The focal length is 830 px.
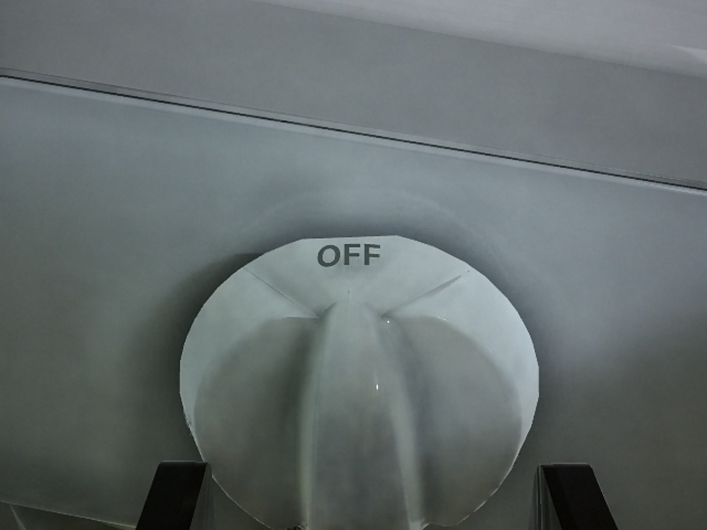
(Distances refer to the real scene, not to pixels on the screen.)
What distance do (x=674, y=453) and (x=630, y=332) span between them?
1.12 inches

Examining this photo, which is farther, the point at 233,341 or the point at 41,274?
the point at 41,274

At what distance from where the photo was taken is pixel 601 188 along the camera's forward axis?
13.7cm

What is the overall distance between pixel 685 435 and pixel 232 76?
0.347 ft

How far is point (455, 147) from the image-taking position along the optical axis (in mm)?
134

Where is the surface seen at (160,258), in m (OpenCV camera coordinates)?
(-0.033, -0.001, 0.143)

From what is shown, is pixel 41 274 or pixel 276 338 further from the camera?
pixel 41 274

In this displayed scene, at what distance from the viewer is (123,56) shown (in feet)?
0.422

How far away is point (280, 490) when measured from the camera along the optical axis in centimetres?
13.8

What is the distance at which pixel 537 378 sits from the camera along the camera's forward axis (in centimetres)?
13.9

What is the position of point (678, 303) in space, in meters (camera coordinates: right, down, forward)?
(0.057, 0.007, 0.145)

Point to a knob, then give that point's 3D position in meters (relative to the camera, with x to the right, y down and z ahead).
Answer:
[360, 377], at (0.001, 0.016, 0.116)

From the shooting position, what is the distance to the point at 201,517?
4.14 inches

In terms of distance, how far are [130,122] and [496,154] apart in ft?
0.194

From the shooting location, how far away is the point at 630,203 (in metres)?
0.138

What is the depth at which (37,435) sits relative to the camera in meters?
0.162

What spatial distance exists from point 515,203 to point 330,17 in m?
0.043
